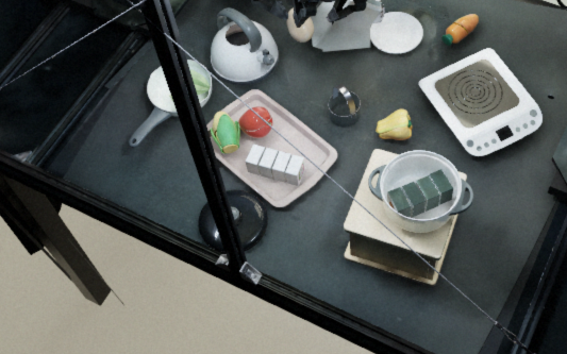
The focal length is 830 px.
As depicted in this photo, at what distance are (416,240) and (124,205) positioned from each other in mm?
506

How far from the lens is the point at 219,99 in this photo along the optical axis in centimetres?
149.9

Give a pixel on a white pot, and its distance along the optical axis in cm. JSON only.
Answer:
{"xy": [404, 165], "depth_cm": 123.3}

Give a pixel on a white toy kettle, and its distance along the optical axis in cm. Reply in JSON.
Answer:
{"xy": [250, 59], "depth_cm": 147.0}

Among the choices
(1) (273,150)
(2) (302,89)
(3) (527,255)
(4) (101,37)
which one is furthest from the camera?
(4) (101,37)

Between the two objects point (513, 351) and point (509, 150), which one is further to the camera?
point (509, 150)

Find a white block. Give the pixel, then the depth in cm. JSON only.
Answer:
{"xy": [294, 175], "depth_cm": 136.3}

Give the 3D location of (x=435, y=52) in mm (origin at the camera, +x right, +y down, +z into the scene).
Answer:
(280, -229, 1509)

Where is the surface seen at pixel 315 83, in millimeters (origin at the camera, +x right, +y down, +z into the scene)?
(58, -170, 1498)

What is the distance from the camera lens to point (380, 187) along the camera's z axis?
3.899ft

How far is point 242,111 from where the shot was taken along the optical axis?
4.851ft

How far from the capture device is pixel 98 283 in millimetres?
2080

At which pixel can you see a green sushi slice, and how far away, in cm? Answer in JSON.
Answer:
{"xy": [427, 186], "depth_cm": 120.0}

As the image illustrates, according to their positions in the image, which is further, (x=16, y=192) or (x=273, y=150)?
(x=16, y=192)

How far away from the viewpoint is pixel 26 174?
1447mm

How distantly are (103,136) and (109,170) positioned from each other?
0.074m

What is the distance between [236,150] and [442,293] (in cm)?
42.9

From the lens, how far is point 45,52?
159.2 cm

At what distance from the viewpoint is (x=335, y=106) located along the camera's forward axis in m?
1.469

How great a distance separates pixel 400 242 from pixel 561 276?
0.901 feet

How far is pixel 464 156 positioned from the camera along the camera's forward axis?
4.574 feet

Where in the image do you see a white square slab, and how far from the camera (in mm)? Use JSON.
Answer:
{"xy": [474, 84], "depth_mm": 1425}
